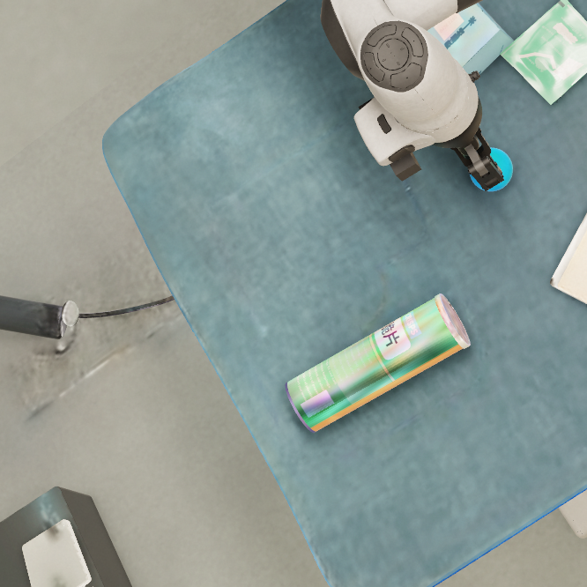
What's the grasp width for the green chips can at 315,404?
About 0.07 m, judging by the image.
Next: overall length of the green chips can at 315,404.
0.20 m, roughly.
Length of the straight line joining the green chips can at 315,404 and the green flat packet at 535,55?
About 0.49 m apart.
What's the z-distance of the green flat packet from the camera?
Maybe 2.64 m.
